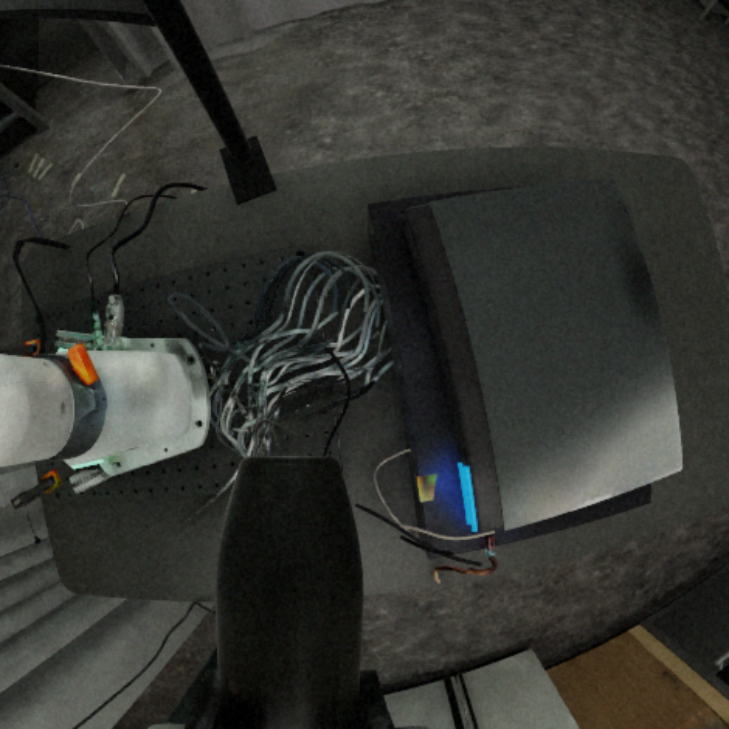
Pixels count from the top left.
estimated depth of the black cylinder at <275, 587> (mm) = 81
farther from camera (the spot at <338, 247> vs the spot at <115, 211>) = spot at <115, 211>
proximity winner the spot at <363, 132> vs the spot at <137, 386> = spot at <137, 386>
estimated depth of the spot at <253, 143> (mm) = 560
sensor-to-spot at <62, 633> distance (mm) = 576
depth at the spot at <162, 374> (mm) = 435
